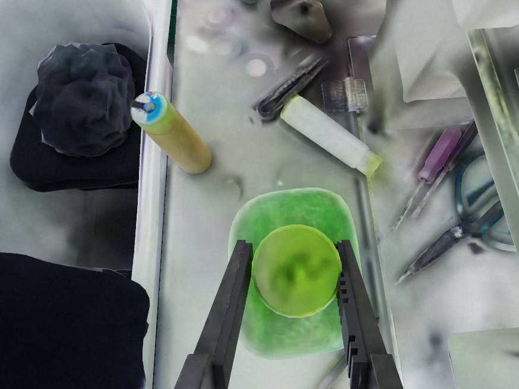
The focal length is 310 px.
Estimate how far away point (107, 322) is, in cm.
27.4
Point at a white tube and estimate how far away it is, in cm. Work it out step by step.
Pixel: (341, 141)
Edge pixels: (286, 103), (375, 170)
Size in the image = √((375 − 286)² + (170 − 103)²) = 111 px
Real size ≈ 12.3 cm
Depth = focal length × real size / size in the image = 310 × 12.3 / 111 = 34.4 cm
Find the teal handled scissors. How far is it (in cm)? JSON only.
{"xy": [426, 256], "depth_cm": 31.8}
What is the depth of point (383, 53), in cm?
36.0
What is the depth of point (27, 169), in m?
0.47
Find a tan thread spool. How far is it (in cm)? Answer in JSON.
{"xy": [166, 123], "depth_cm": 25.0}
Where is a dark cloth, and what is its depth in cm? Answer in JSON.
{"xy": [66, 113], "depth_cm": 43.1}
